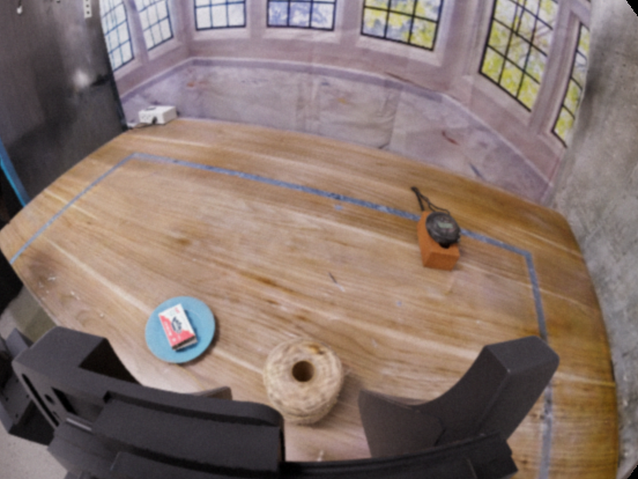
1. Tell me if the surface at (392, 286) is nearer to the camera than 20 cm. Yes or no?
no
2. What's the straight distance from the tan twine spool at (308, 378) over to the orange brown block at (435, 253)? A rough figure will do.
27 cm
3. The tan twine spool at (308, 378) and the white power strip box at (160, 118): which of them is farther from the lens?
the white power strip box
